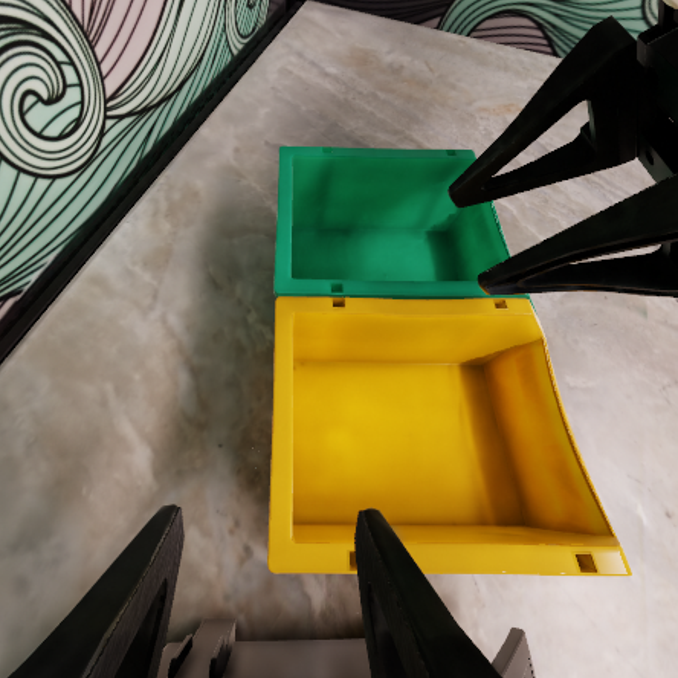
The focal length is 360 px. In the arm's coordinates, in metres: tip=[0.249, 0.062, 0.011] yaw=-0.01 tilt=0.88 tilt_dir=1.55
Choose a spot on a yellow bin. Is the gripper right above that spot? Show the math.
Yellow bin: at (380, 374)
Where the gripper would land: (272, 513)
Error right in the image ≈ 0.072 m
Error up in the image ≈ 0.080 m
Image right, in the arm's axes = (cos(yaw), sin(yaw)) = (cos(-0.01), sin(-0.01)) = (1.000, -0.010)
Image up, in the arm's axes = (-sin(yaw), cos(yaw)) = (0.010, 1.000)
Move = error right × image right + error up × image up = 0.072 × (1.000, -0.010) + 0.080 × (0.010, 1.000) = (0.073, 0.079) m
Goal = tip + move = (0.249, 0.062) + (0.073, 0.079) = (0.322, 0.141) m
Length of the move = √(0.073² + 0.079²) = 0.108 m
Lined up (within 0.02 m)? 0.108 ≥ 0.02, so no
